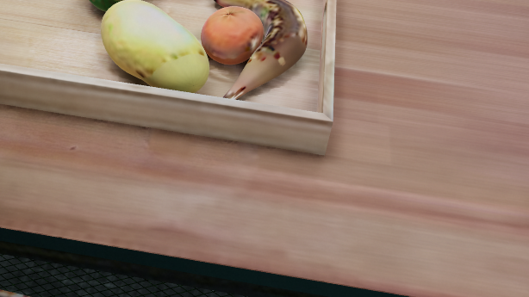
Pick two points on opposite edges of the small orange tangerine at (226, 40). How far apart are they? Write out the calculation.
Physical span ≈ 5.4 cm
Edge pixels: (212, 59), (250, 10)
Span in the image = √((250 - 212)² + (59 - 10)²) = 62 px
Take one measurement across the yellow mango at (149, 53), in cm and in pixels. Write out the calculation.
Physical span ≈ 5.6 cm
Edge pixels: (134, 75), (175, 20)
Span in the image = √((175 - 134)² + (75 - 20)²) = 69 px
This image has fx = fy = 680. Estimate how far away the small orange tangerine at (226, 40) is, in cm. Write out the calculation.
Distance = focal length × physical span / span in the image = 680 × 5.4 / 62 = 59.2 cm
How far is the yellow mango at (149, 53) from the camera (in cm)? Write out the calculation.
Distance = focal length × physical span / span in the image = 680 × 5.6 / 69 = 55.2 cm
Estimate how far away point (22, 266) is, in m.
1.006
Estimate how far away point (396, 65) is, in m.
0.622
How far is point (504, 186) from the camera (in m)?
0.513
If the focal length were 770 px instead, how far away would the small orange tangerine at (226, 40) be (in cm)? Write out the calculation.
Distance = focal length × physical span / span in the image = 770 × 5.4 / 62 = 67.1 cm
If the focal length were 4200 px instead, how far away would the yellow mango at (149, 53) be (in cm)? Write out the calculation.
Distance = focal length × physical span / span in the image = 4200 × 5.6 / 69 = 340.9 cm
